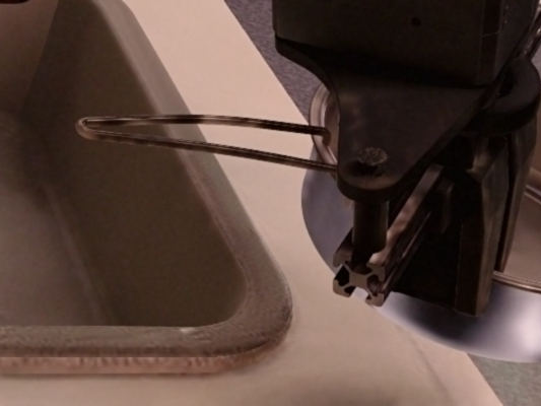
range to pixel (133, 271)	19.3 in
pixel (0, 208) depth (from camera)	21.2 in
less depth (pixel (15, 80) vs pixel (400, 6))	pixel (400, 6)
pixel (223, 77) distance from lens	21.3 in
